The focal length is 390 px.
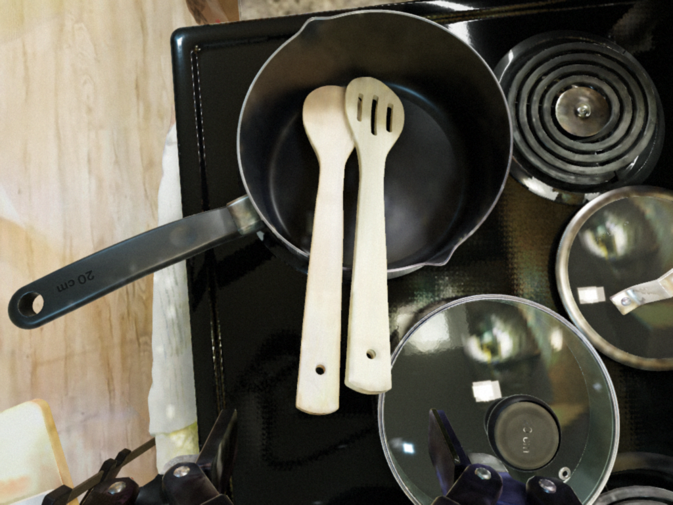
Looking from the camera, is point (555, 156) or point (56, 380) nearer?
point (555, 156)

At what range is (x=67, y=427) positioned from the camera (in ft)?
4.05

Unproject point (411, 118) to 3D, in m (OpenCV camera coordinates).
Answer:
(0.073, -0.132, 0.380)

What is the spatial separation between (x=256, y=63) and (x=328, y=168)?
0.18m

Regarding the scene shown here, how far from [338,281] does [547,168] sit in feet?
0.84

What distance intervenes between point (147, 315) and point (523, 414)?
1.25 meters

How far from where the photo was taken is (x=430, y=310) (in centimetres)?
37.3

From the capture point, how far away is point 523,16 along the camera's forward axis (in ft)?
1.34

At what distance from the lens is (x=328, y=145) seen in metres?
0.33

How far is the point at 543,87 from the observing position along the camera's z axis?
387 millimetres

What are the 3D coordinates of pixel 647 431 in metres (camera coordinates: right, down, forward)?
(0.288, 0.166, 0.358)

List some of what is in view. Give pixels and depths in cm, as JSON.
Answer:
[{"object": "black pot", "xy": [451, 101], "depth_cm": 35.9}, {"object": "wooden spoon", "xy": [378, 374], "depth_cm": 22.0}]

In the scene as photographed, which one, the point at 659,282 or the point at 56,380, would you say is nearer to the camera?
the point at 659,282

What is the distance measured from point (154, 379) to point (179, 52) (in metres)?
0.35

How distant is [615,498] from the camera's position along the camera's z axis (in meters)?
0.34

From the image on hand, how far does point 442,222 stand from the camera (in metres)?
0.37

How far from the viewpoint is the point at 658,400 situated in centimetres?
36.1

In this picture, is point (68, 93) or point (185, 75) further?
point (68, 93)
